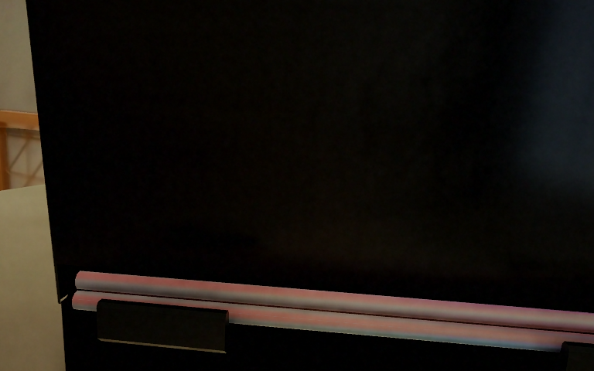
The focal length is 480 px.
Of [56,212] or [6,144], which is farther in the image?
[6,144]

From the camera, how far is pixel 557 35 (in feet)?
0.436

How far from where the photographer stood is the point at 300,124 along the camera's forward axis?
146 mm

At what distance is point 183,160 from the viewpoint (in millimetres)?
152

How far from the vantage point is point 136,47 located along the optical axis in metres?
0.146

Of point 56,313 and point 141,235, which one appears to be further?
point 56,313

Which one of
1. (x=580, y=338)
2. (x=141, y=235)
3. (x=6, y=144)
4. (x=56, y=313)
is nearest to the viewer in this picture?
(x=580, y=338)

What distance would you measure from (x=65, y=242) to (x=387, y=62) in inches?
4.76

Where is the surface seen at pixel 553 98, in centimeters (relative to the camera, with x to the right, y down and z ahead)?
(7.3, -2.5, 13.7)

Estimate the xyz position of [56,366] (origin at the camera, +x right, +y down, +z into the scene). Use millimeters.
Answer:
(-91, 69, 181)

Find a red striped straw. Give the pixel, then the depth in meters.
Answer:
(388, 329), 0.137 meters

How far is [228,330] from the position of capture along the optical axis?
13.6 centimetres

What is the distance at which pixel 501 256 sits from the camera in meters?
0.148

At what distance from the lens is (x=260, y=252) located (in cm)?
15.7

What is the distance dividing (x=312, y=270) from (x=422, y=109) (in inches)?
2.40

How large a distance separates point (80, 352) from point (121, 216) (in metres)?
0.055

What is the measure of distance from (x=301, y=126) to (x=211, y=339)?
0.220 ft

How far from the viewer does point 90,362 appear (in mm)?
173
